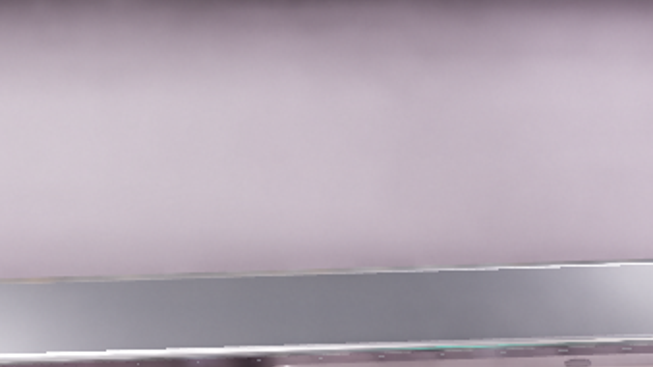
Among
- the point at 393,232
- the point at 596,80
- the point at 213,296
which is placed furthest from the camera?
the point at 596,80

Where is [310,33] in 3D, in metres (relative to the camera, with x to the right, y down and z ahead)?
(-0.006, -0.054, 0.244)

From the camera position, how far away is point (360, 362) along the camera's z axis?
14.5cm

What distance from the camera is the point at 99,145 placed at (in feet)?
0.749

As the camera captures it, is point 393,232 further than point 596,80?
No

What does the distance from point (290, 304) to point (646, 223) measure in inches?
5.44

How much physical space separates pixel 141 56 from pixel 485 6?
12.6 centimetres

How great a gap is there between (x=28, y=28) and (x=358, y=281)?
0.176 metres

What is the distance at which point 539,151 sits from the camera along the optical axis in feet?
0.741

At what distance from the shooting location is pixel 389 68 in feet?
0.782

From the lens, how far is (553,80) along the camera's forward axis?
0.774 ft

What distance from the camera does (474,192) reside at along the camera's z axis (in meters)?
0.220

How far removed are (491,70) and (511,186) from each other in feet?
0.145

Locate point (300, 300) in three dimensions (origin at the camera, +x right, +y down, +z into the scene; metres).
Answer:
(-0.005, 0.024, 0.135)

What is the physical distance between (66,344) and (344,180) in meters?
0.113

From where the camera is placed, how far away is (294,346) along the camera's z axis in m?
0.131

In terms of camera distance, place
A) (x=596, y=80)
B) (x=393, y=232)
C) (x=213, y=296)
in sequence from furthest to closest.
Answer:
(x=596, y=80) → (x=393, y=232) → (x=213, y=296)

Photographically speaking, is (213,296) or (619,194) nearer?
(213,296)

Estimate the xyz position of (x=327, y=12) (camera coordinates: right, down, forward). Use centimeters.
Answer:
(0.0, -6.2, 24.7)

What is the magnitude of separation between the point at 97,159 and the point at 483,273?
14.4cm

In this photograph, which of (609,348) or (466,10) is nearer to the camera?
(609,348)

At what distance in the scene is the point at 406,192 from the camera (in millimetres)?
221

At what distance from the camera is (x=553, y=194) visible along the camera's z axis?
0.220 meters
